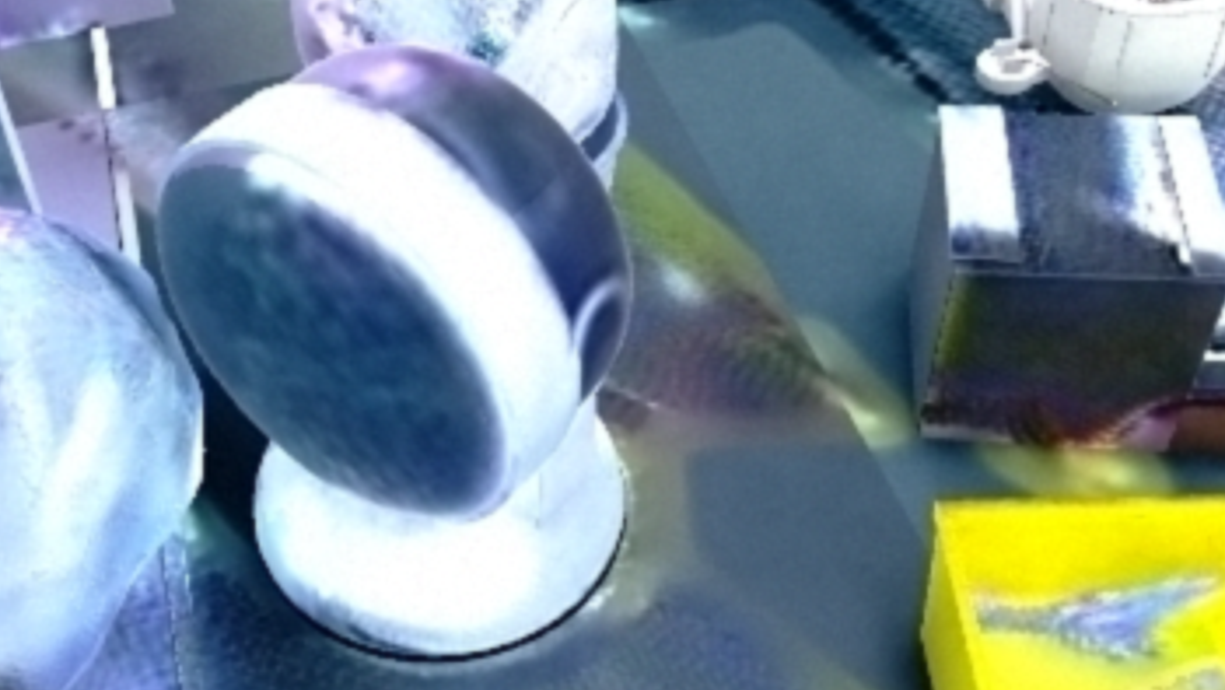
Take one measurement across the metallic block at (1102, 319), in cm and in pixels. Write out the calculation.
Actual span ≈ 17.2 cm
Opposite edges: (1097, 448), (1112, 115)
Apparent span = √((1112 − 1097)² + (448 − 115)²) = 333 px
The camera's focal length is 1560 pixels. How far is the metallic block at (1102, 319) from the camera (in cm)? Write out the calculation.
Depth = focal length × actual span ÷ apparent span = 1560 × 17.2 ÷ 333 = 80.6 cm
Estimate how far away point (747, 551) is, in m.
0.784
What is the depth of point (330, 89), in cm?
63.1
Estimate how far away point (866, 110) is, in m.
1.027
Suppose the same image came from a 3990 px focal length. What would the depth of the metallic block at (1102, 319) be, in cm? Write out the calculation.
Depth = focal length × actual span ÷ apparent span = 3990 × 17.2 ÷ 333 = 206.1 cm
